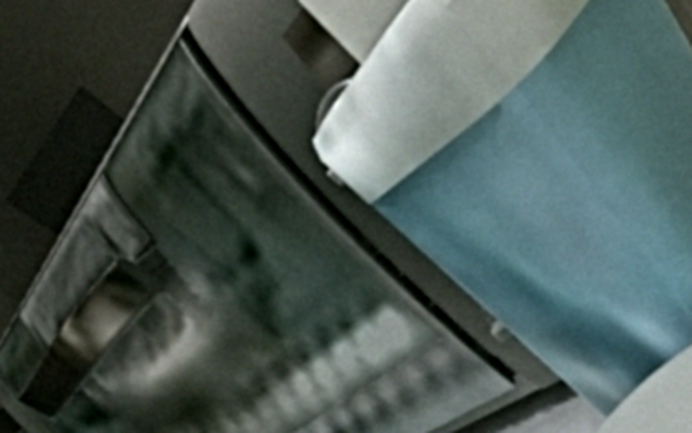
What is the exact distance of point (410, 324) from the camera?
0.611 ft

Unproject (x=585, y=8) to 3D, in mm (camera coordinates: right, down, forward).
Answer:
(35, -30, 59)

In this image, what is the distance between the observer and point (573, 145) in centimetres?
5.4

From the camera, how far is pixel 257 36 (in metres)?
0.170

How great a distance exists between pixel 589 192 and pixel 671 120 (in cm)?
2.5

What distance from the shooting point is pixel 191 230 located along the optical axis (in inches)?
8.74

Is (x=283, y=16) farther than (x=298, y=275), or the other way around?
(x=298, y=275)

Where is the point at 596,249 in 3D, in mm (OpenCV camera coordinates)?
(39, 5, 60)

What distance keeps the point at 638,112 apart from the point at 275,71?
0.432 ft

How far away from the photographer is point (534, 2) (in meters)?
0.052

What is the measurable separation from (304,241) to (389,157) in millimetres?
120

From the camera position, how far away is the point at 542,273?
7.2 centimetres

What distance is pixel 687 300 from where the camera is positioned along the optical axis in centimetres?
5.7

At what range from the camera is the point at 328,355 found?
216 mm

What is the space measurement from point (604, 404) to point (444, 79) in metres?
0.087
